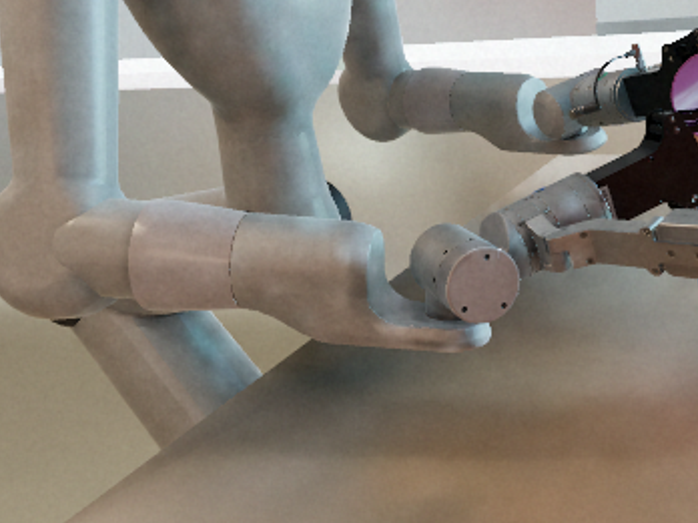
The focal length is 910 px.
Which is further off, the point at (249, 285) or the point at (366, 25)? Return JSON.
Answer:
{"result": "point at (366, 25)"}
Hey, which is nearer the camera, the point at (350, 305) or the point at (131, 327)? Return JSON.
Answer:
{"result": "point at (350, 305)"}
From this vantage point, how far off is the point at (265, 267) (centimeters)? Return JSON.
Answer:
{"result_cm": 68.7}
